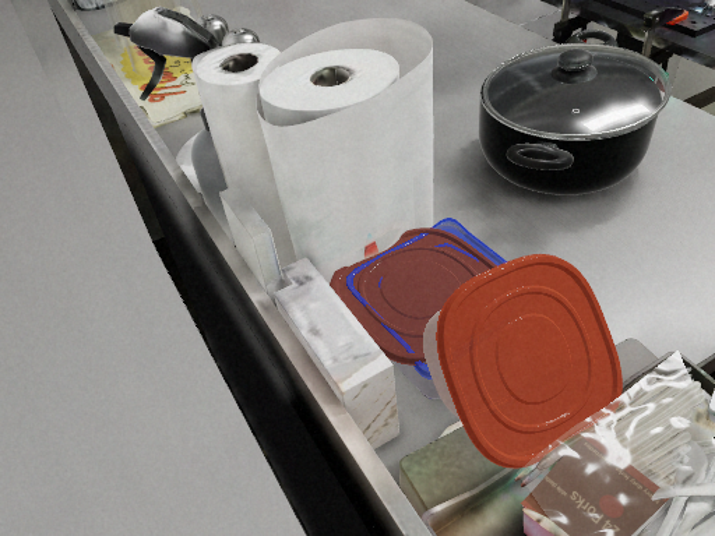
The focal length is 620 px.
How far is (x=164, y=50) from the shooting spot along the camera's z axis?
70.0 centimetres

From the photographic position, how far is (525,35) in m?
1.24

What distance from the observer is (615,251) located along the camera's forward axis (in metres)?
0.79

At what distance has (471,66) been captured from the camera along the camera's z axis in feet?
3.84

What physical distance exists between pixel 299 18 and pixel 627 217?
906mm

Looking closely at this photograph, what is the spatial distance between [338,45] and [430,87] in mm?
120

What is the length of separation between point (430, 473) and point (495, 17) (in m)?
1.07

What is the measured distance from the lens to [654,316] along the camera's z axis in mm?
707

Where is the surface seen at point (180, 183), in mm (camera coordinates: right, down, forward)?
(-230, -110, 806)

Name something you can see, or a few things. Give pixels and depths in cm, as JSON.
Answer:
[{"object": "paper towel roll", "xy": [345, 117], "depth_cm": 56.1}, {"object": "glass lid", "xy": [617, 97], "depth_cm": 80.4}, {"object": "black pot", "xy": [605, 164], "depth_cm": 81.2}]

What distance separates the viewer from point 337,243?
2.149ft

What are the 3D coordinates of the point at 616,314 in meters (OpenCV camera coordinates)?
(0.298, 0.054, 0.713)

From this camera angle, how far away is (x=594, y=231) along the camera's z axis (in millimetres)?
817

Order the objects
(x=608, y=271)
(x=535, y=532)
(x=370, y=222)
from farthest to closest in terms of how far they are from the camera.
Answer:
(x=608, y=271) → (x=370, y=222) → (x=535, y=532)

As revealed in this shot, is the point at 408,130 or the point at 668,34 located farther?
the point at 668,34

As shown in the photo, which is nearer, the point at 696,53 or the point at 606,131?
the point at 606,131

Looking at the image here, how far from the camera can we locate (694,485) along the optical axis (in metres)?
0.46

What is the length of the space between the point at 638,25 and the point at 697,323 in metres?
0.68
